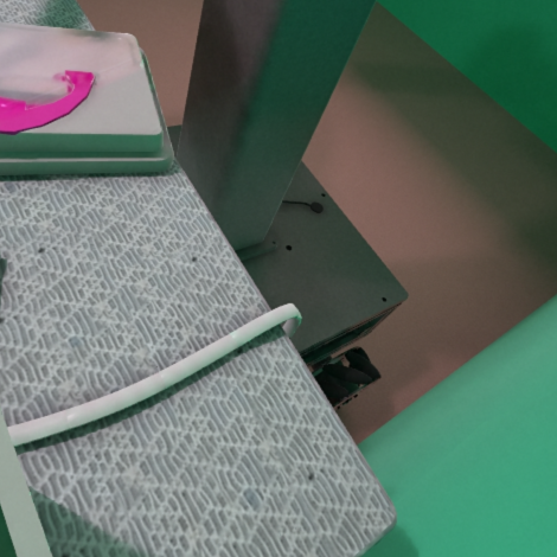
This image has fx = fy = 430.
Question: The surface at <398, 154> farther than the surface at <527, 398> by? [m]
Answer: 1.321

Question: How far does the white cord seen at <49, 422> lie from the point of view of this shot? [m]
Answer: 0.150

Question: 0.2 m: is the surface at <397, 479> farther than that from the camera? Answer yes or no.
Answer: Yes.

Question: distance from camera to the surface at <222, 11>? [m]
Answer: 0.458

Question: Taking 1 m as the threshold, is the surface at <215, 202> beyond it from the camera? Answer yes or no.
Answer: No.

Question: What distance is the surface at <354, 136> from the camera at? [m]
Answer: 1.649

